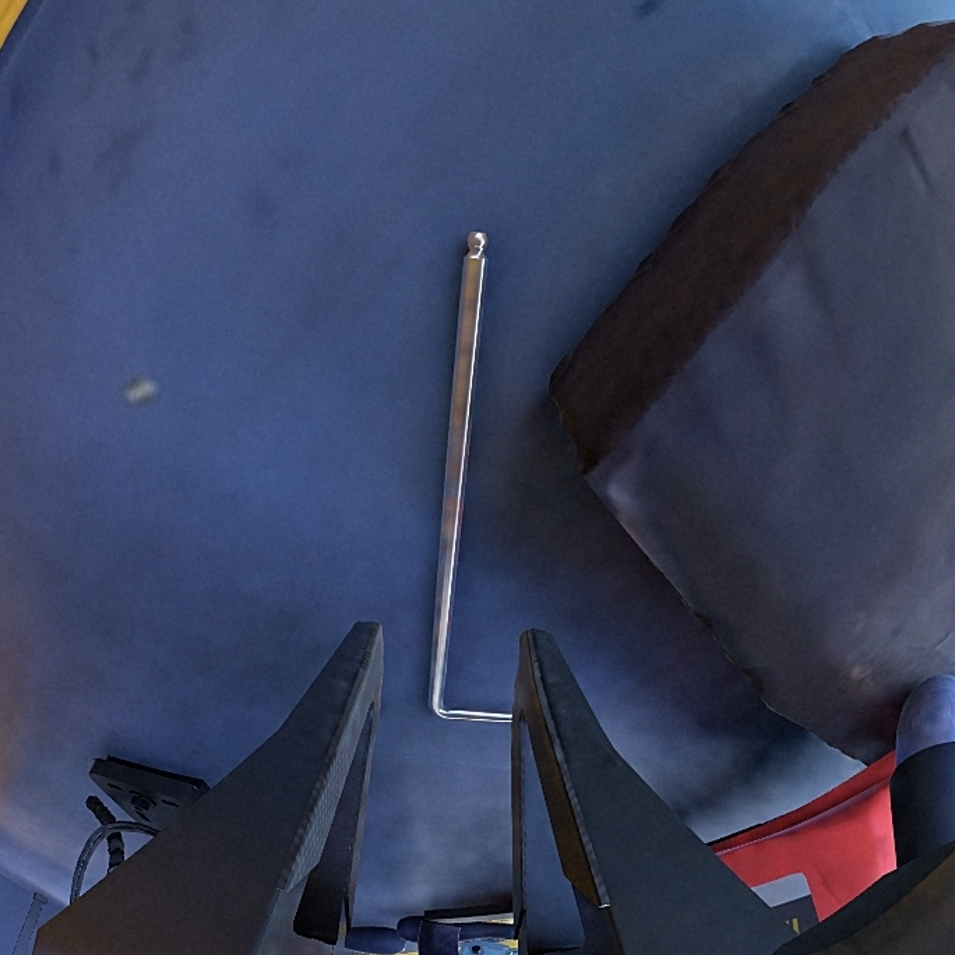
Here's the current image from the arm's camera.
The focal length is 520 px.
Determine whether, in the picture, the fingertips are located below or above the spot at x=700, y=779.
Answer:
above
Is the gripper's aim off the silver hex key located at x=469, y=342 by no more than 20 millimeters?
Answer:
nope
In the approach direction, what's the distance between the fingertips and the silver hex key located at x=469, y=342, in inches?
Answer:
1.3 inches
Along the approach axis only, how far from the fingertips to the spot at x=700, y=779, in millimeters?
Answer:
17 millimeters
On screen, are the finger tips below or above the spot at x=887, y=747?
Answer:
above
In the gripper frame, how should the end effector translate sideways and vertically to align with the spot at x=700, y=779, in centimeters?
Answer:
right: 11.0 centimeters / down: 14.5 centimeters
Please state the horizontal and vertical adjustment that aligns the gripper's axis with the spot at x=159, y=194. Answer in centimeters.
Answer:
left: 6.3 centimeters / up: 8.3 centimeters
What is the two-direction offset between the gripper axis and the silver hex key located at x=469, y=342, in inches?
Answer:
right: 0.1 inches / up: 1.9 inches
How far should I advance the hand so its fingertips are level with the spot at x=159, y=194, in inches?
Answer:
1.5 inches
